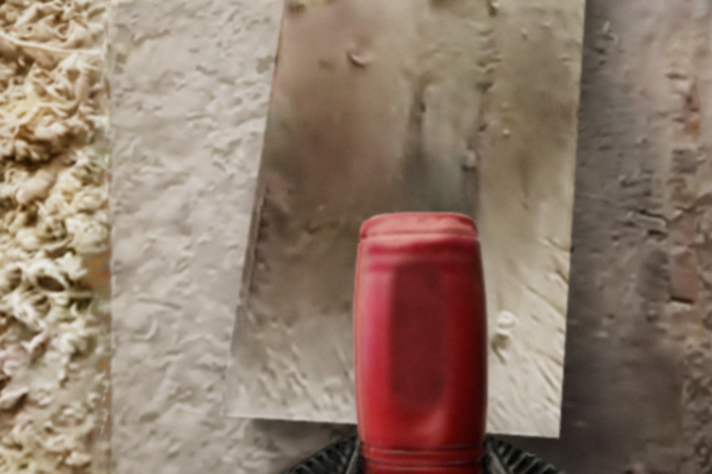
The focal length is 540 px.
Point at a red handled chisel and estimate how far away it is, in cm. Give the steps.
Position in the image: (425, 440)
Endpoints: (354, 365), (487, 365)
Size in the image = 487 - 354 = 133 px
Real size ~ 3.5 cm
Distance = focal length * real size / size in the image = 540 * 3.5 / 133 = 14.2 cm
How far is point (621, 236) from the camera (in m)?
0.234
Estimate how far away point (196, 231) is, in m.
0.235
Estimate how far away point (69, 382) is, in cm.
22.4
